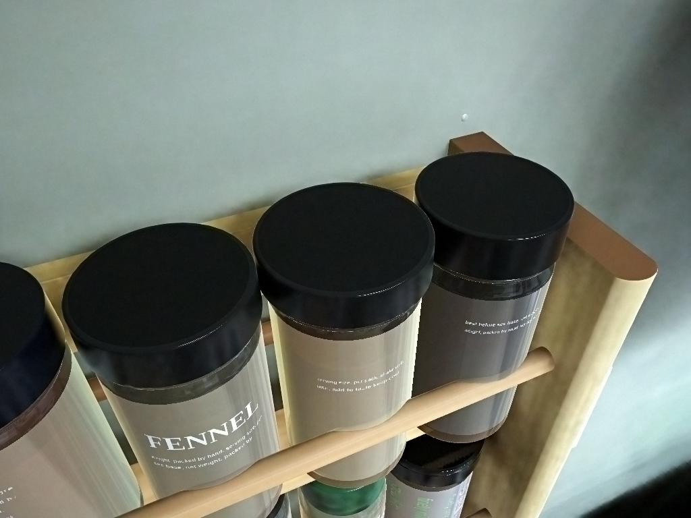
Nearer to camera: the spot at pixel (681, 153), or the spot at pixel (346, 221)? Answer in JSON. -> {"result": "spot at pixel (346, 221)"}
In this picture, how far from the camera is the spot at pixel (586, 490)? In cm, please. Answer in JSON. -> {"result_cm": 61.7}
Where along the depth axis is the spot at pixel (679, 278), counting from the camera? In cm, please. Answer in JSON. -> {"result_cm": 39.2}
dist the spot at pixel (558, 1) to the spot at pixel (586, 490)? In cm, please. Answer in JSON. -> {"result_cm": 56.9}
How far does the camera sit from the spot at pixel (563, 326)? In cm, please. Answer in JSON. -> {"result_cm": 19.4}
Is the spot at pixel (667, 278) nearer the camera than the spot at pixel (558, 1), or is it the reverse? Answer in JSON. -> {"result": "spot at pixel (558, 1)"}
